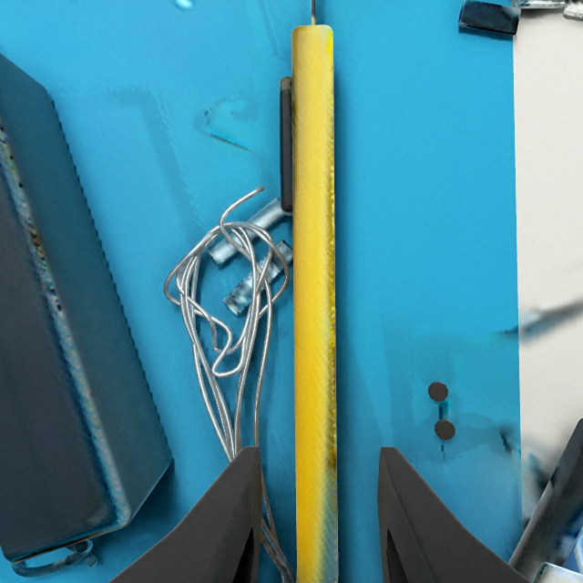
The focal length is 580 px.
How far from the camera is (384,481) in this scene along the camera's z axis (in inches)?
4.01

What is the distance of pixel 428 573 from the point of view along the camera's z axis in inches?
2.71

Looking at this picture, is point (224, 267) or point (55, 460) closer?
point (55, 460)

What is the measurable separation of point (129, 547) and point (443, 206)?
10.7 centimetres

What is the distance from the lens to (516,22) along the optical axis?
0.421 ft

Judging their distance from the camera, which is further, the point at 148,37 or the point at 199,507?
the point at 148,37

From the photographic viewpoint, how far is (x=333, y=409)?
0.379ft

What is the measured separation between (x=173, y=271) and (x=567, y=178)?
0.302 feet

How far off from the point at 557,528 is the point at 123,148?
12.4 centimetres

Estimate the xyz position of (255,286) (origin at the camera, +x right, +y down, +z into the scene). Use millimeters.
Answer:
(-8, -1, 126)

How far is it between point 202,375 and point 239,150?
0.053 metres

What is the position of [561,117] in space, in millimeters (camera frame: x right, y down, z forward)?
(62, -40, 133)

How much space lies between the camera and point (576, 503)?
0.117 m

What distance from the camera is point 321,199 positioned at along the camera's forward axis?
4.50 inches

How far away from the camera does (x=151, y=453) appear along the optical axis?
12.1cm

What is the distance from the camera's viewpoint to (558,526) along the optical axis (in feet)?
0.387
